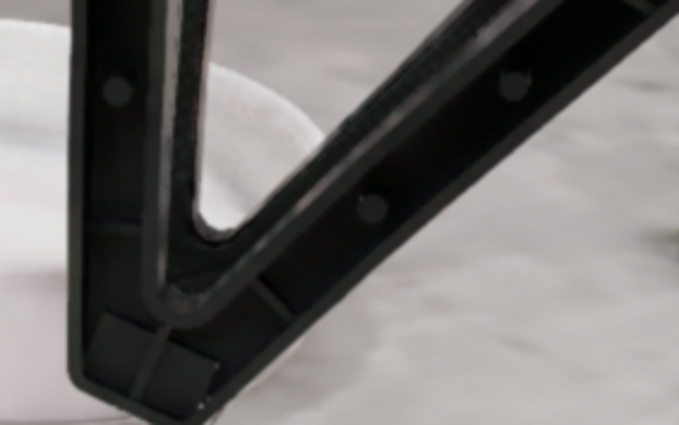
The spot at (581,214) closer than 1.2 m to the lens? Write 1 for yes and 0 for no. 1
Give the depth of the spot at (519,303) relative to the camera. about 0.654 m
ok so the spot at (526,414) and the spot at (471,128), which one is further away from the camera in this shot the spot at (526,414)
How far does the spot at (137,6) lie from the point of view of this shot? about 0.375 m
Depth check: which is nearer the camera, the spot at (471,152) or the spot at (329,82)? the spot at (471,152)
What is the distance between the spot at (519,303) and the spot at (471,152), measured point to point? about 0.282 m
